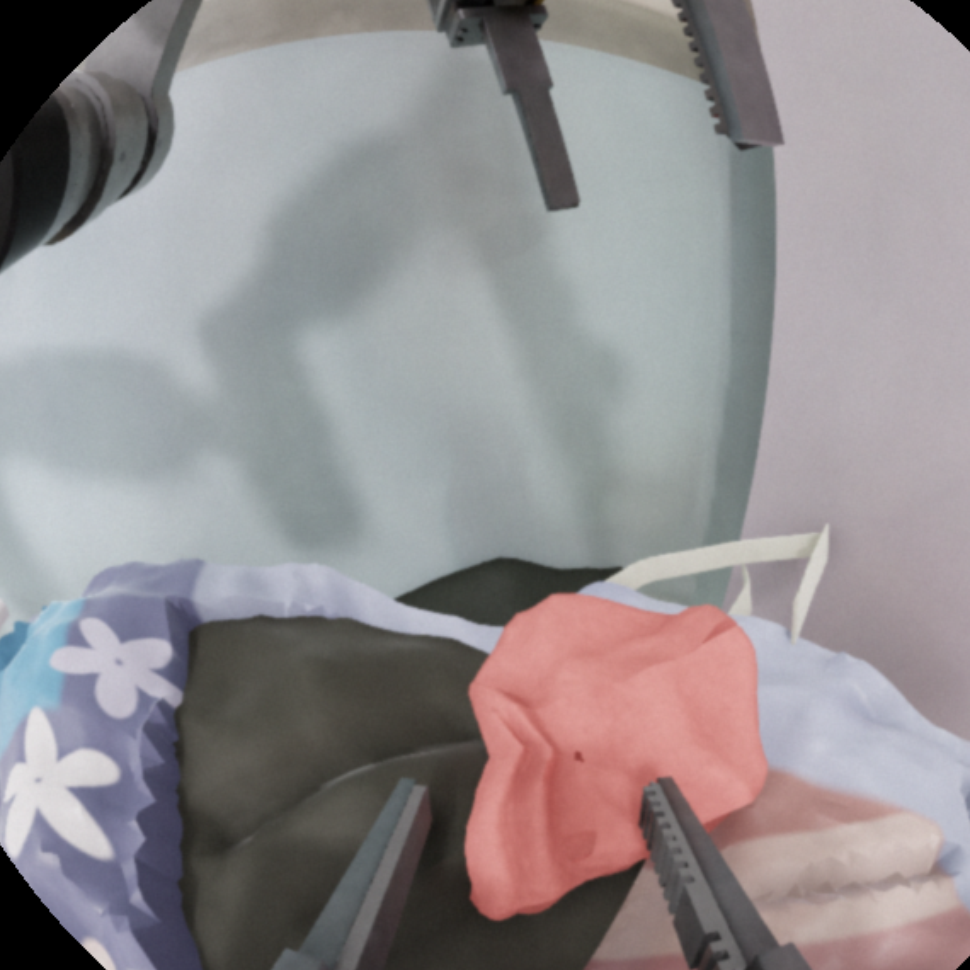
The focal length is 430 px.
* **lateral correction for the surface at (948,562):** right
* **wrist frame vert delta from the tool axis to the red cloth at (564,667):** 0.9 in up
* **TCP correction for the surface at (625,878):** 1.0 in right, then 1.4 in down
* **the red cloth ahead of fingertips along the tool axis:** 1.5 in
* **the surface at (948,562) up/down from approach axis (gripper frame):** 1.5 in up
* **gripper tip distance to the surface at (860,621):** 10.3 in
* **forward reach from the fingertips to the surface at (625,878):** 0.2 in
